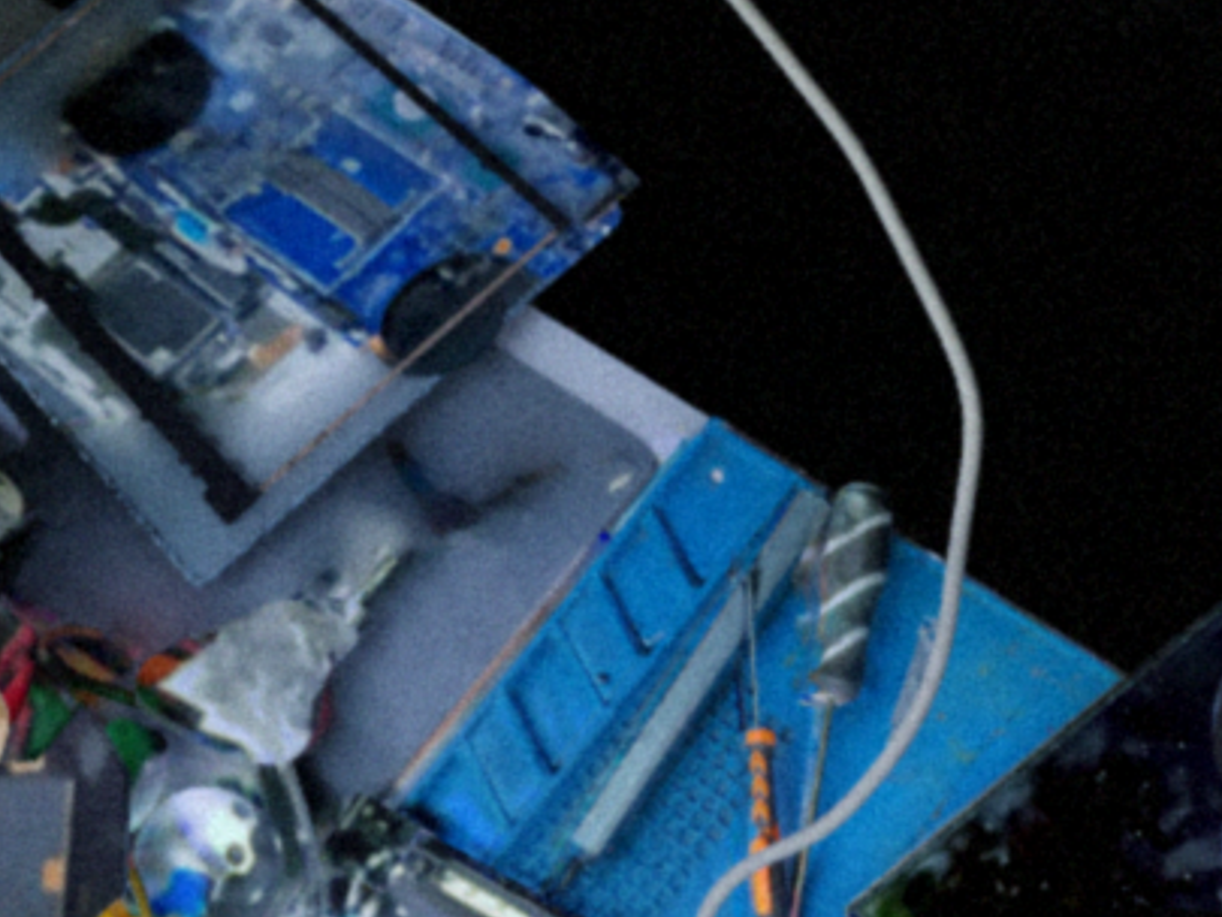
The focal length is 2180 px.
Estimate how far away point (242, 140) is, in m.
1.087
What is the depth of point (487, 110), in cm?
105.7
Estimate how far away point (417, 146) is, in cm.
105.8
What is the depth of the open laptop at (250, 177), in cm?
107.8
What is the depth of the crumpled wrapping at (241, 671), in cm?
94.6
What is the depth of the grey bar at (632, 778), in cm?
88.2
